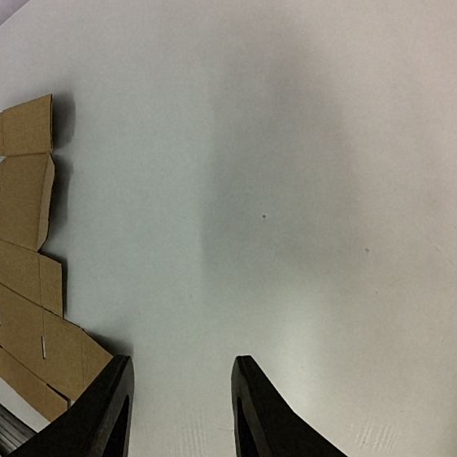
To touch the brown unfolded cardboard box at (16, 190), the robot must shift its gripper 0.191 m to the left, 0.008 m up and 0.196 m forward.
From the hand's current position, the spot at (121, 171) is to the left.
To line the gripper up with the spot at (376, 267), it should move 0.113 m to the right and 0.005 m up.
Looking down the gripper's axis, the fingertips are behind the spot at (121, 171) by 0.145 m.
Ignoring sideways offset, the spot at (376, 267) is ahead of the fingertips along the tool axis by 0.052 m.
